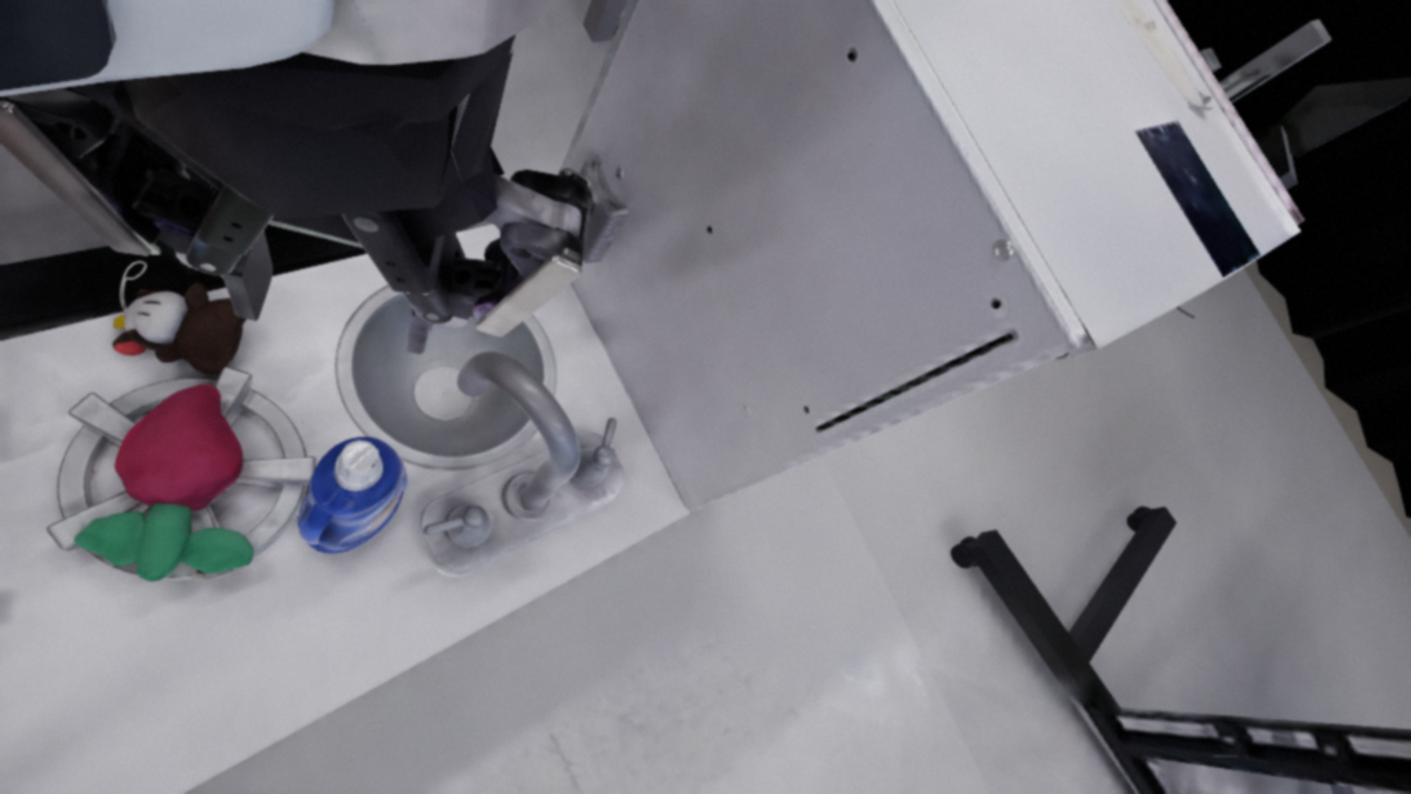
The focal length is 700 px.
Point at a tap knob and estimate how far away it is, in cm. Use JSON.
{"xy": [600, 456], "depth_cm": 51.0}
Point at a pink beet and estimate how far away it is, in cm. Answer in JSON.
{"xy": [178, 443], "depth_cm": 41.0}
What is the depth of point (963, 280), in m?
0.306
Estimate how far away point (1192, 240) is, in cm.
34.8
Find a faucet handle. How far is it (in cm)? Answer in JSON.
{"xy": [466, 517], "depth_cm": 45.8}
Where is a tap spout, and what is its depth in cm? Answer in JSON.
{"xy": [525, 382], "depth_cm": 40.2}
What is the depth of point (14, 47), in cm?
7.8
